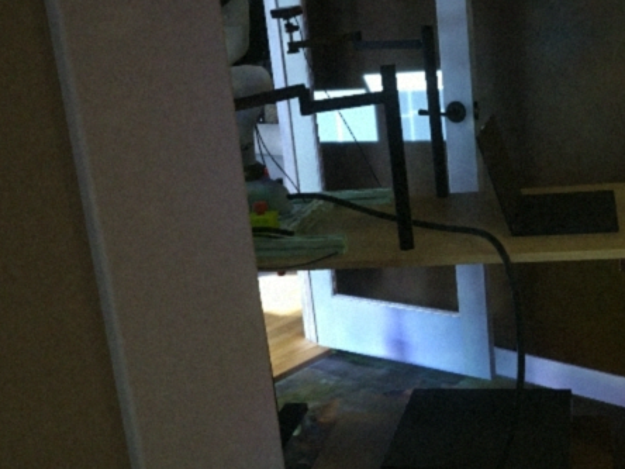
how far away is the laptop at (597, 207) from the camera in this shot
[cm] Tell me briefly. Roughly 193 cm.
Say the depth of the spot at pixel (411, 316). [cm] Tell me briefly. Around 291 cm.
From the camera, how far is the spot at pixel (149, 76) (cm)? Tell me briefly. It's 75 cm away.
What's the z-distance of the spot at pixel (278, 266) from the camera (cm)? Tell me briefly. 190 cm.
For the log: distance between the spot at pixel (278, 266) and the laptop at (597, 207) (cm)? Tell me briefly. About 76 cm, straight-line.
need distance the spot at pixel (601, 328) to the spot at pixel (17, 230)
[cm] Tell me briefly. Just about 220 cm.
